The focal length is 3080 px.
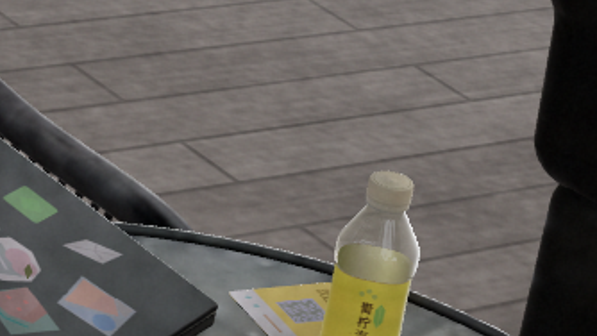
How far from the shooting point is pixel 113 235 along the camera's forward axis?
2.228 m

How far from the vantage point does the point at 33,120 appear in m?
2.522

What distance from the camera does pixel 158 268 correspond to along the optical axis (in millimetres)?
2217

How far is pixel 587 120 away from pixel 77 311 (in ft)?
1.400

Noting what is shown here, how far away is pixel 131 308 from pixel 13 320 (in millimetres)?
102

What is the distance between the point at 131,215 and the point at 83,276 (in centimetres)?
26.4

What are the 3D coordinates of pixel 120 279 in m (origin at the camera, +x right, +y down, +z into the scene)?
(-0.126, 0.079, 2.188)

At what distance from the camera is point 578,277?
235.1 centimetres

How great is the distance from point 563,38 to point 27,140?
18.85 inches

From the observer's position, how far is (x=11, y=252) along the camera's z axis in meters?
2.159

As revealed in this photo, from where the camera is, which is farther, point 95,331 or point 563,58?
point 563,58

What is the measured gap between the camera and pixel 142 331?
84.60 inches

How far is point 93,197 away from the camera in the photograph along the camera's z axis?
8.097ft

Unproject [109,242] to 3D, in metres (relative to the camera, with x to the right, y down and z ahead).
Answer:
(-0.136, 0.053, 2.219)

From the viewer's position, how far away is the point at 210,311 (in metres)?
2.202
